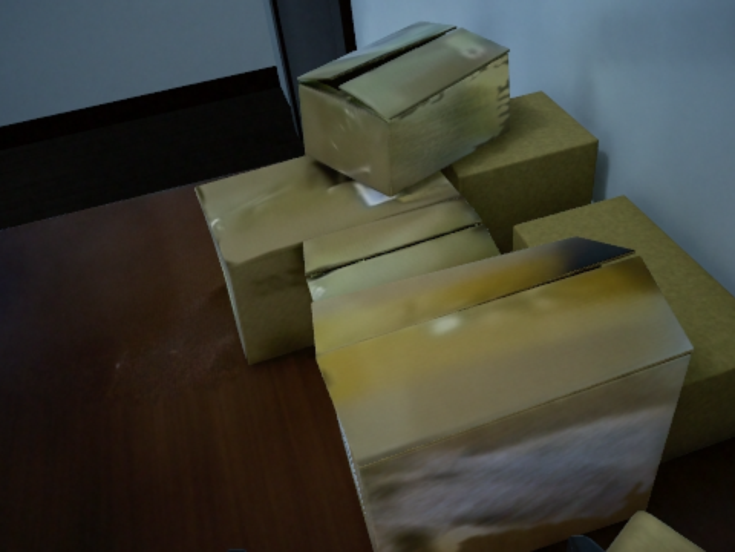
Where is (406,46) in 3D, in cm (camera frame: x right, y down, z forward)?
(2.6, -15.2, 46.1)

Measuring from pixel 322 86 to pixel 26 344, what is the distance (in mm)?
291

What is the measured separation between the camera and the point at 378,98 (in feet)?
1.38

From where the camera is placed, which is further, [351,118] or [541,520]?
[351,118]

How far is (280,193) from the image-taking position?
46.8 centimetres

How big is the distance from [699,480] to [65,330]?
44.3cm

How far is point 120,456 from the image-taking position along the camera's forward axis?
0.43m

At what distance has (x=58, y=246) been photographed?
0.61 m

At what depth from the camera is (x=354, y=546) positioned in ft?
1.22

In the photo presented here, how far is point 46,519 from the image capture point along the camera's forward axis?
40.7 centimetres

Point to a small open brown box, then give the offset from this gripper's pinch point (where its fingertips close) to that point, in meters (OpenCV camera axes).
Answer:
(391, 140), offset (0.008, -0.130, 0.308)

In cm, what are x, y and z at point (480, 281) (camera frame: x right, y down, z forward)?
(5.3, 0.2, 32.4)

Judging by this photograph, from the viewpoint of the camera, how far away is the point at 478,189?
1.533 ft

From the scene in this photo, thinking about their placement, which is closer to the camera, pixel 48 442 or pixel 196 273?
pixel 48 442

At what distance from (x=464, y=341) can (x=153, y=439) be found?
0.24 m

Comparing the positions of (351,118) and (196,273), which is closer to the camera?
(351,118)

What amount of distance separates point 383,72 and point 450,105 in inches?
1.87

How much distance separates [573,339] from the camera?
0.941ft
